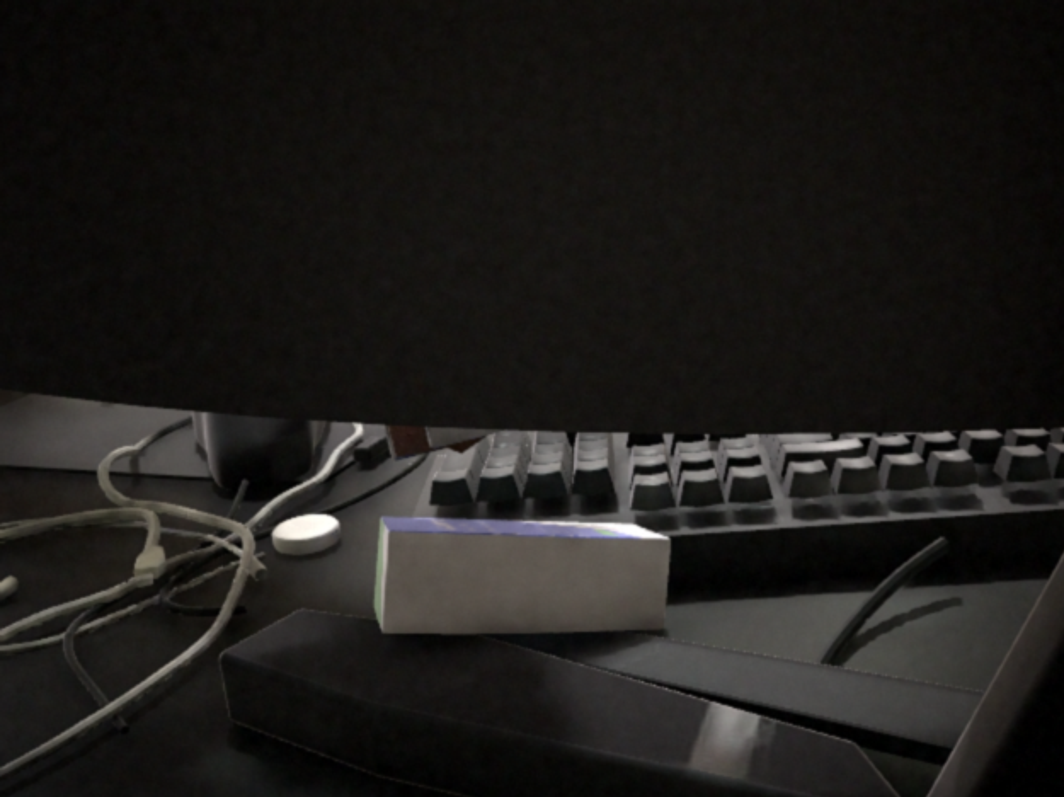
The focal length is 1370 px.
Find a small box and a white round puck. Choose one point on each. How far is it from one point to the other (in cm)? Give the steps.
Small box: at (567, 574), depth ≈ 45.7 cm
White round puck: at (324, 530), depth ≈ 58.4 cm
Gap across the image ≈ 11.2 cm
Depth gap = 58.4 - 45.7 = 12.7 cm
Straight-line distance = sqrt(gap across the image^2 + depth gap^2) = sqrt(11.2^2 + 12.7^2) = 16.9 cm
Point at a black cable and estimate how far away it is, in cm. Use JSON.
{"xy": [174, 607], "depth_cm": 52.8}
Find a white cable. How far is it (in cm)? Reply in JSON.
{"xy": [126, 699], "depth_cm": 46.2}
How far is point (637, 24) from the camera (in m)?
0.293
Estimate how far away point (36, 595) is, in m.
0.559
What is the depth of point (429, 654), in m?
0.439
